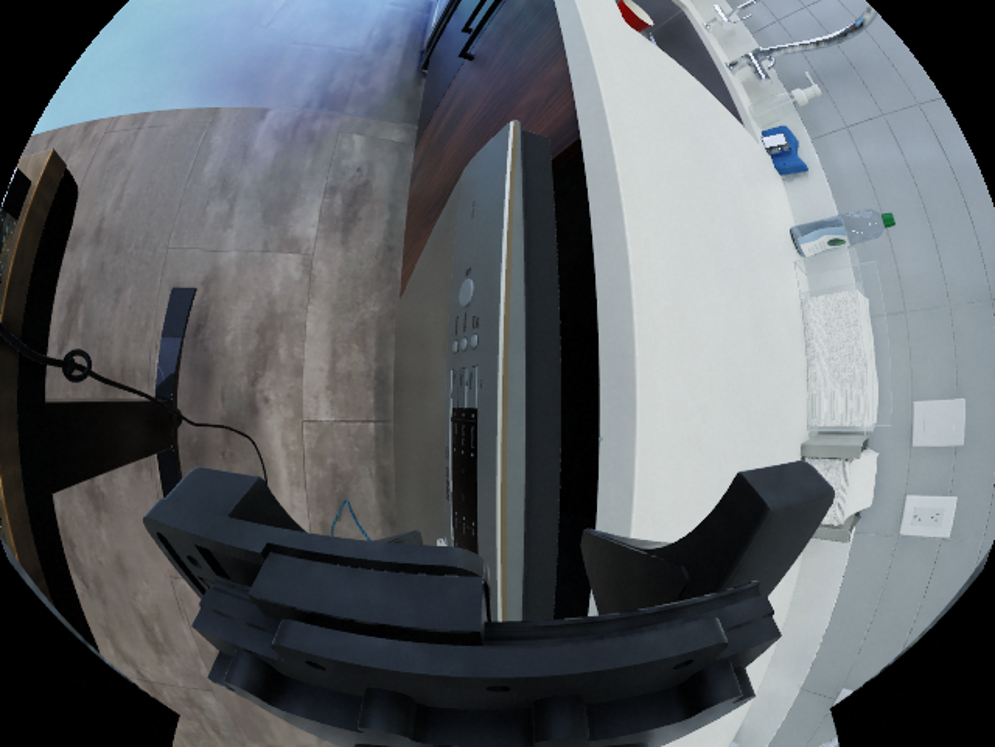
In end-effector terms, how much left/right and up/down until the tool tip points at point (x=608, y=84)?
Answer: 3.9 inches to the right / 10.6 inches up
Tell me how much farther the gripper must advance to line up with the dishwasher door located at (x=462, y=495).
Answer: 3.8 inches
What is the separation between the fingertips and point (x=664, y=445)?
Answer: 5.6 inches
The dishwasher door located at (x=462, y=495) sits on which side of the fingers, left or right?
Answer: left
Would the gripper have to move left or right to meet point (x=597, y=203)?
Answer: right
